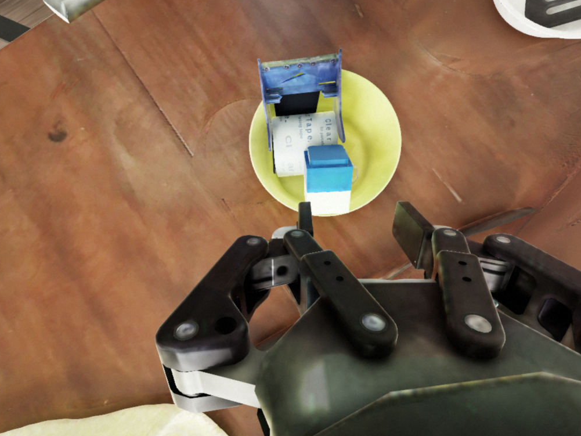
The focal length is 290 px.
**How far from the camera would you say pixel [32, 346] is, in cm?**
26.6 cm

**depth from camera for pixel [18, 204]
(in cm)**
27.9 cm

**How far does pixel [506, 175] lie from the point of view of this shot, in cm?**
26.8 cm

